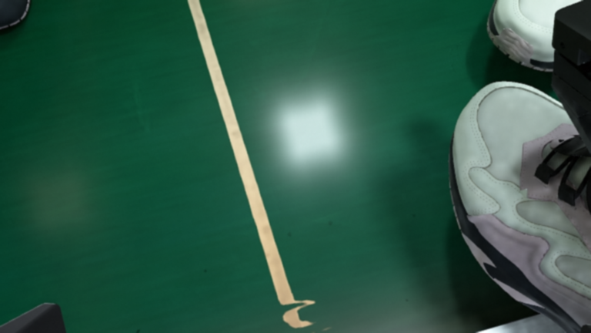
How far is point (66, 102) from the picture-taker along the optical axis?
1.669 ft

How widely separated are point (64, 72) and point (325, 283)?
0.317m

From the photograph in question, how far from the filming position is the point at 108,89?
0.512m

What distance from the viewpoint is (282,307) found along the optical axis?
419 millimetres

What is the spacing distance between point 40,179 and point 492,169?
1.204 feet

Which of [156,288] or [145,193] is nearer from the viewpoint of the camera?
[156,288]

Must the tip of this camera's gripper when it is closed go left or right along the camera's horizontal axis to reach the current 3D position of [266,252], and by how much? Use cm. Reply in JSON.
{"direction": "left", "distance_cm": 2.7}

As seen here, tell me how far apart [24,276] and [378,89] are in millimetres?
336

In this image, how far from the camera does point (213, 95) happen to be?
50.4 cm

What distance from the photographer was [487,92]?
37.4 cm

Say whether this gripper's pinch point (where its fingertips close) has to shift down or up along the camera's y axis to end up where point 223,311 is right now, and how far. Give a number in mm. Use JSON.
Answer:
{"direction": "down", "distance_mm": 76}

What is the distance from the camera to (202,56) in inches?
20.64

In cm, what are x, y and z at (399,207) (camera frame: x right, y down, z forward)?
(8.4, 3.4, 44.9)

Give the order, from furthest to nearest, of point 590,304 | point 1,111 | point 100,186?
point 1,111 → point 100,186 → point 590,304

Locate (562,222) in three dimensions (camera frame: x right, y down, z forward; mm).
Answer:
(143, 30, 295)

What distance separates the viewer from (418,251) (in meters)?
0.433

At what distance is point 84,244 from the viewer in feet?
1.469

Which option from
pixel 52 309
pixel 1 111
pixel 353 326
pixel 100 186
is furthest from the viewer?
pixel 1 111

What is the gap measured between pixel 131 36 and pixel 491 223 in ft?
1.247

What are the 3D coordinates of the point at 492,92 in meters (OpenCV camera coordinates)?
(0.133, -0.050, 0.375)

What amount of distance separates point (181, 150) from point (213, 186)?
46 millimetres

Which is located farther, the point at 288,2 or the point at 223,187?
the point at 288,2

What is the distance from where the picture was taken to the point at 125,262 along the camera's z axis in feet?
1.442

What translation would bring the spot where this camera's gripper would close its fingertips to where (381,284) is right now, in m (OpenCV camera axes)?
(0.062, 0.057, 0.315)

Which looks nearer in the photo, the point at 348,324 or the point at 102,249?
the point at 348,324

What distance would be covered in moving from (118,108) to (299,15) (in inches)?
7.65

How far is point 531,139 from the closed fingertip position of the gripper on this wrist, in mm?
276
